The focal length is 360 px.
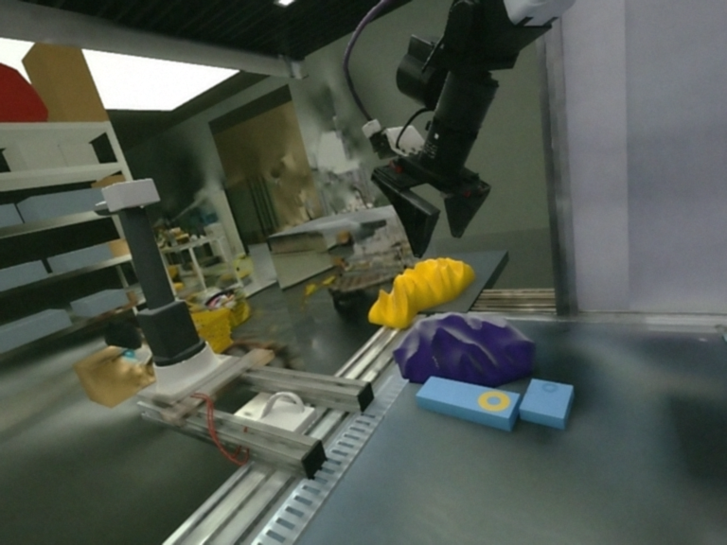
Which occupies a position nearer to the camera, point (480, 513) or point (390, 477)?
point (480, 513)

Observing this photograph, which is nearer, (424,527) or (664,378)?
(424,527)

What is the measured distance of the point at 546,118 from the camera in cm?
48.1

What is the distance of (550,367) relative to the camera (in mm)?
448

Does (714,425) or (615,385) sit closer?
(714,425)

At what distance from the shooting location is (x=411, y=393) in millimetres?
464

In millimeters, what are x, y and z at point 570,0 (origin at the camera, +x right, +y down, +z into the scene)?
(172, -227, 296)

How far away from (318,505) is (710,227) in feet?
1.877

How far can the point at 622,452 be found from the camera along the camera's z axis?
12.37 inches

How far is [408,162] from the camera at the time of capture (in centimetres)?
44.1

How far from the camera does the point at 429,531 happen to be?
0.942 ft

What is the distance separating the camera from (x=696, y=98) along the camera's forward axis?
424 millimetres

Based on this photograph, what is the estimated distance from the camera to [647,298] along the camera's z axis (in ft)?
1.703

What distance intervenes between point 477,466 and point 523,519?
0.060 meters

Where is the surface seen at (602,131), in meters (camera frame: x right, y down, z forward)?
(0.322, -0.190, 0.478)

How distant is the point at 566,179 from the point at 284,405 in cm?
49.9

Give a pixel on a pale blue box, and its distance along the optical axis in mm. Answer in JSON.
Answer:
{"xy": [463, 403], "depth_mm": 396}

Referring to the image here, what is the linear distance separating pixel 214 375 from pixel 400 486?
0.344 metres
